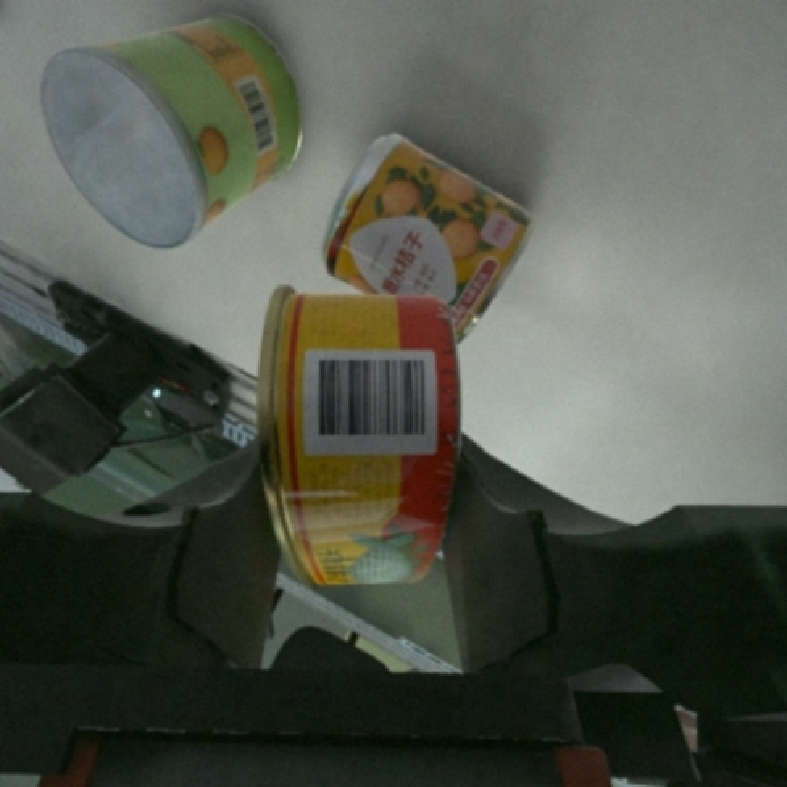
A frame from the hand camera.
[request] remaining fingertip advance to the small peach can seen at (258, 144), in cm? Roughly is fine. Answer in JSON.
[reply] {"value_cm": 13}
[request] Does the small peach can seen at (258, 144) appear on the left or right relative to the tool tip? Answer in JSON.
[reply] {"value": "left"}
